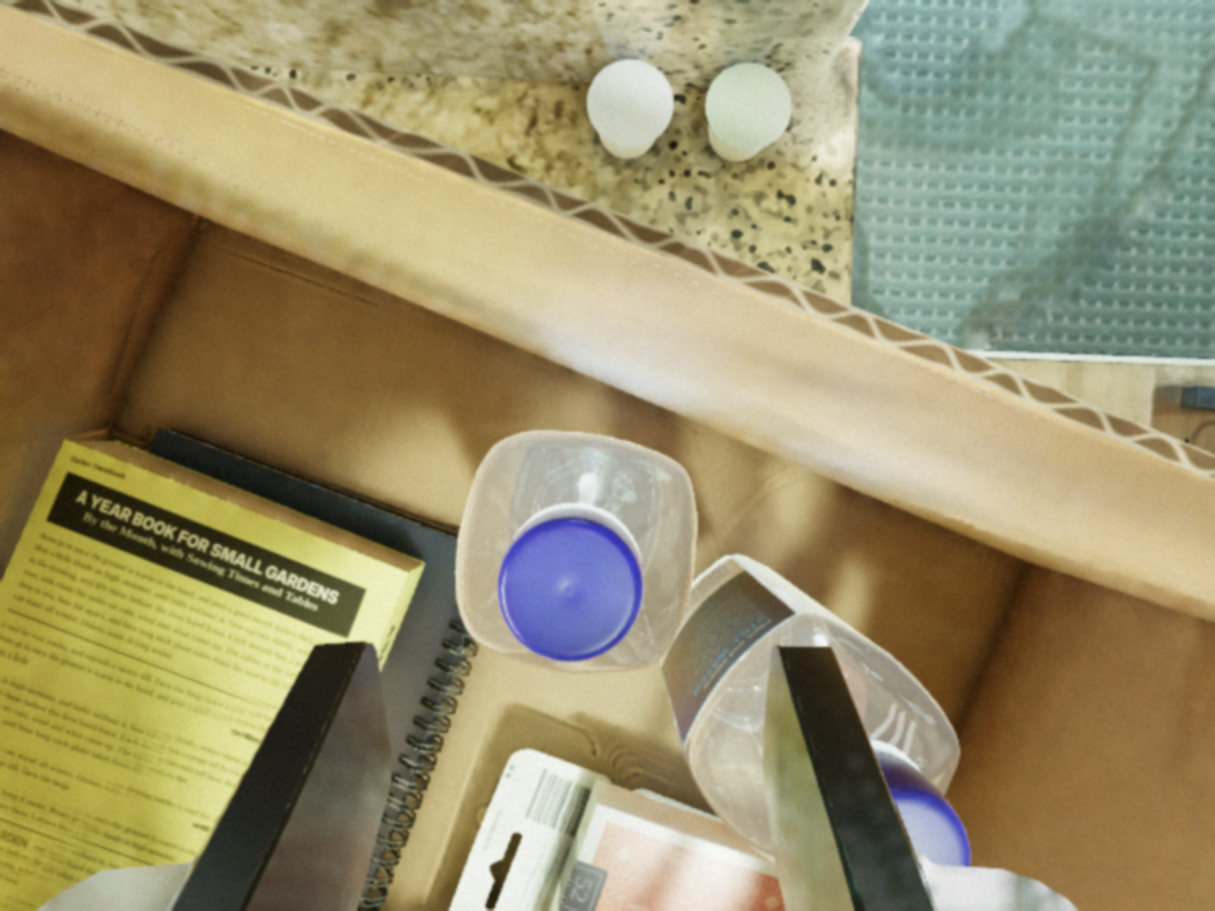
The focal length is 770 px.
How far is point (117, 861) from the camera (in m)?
0.29
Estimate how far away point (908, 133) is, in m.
1.18
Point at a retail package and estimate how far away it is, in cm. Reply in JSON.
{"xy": [545, 782], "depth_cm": 30.9}
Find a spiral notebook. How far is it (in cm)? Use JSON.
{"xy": [435, 652], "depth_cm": 31.9}
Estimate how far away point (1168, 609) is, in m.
0.25
